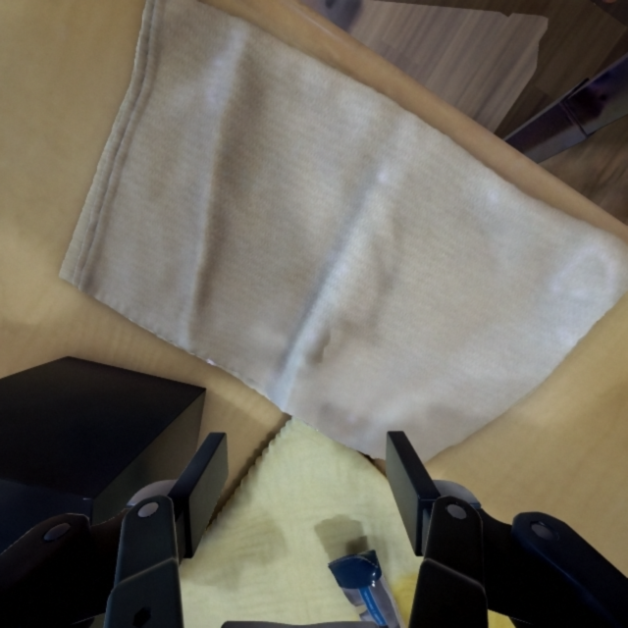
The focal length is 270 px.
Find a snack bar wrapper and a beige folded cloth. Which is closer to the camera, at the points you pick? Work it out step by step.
Snack bar wrapper: pixel (363, 587), depth ~ 20.4 cm
Beige folded cloth: pixel (210, 180), depth ~ 17.7 cm
Comparison: 17.7 < 20.4
Closer to the camera: beige folded cloth
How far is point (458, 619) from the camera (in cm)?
4.6
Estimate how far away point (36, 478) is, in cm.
11.8
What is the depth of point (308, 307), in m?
0.196
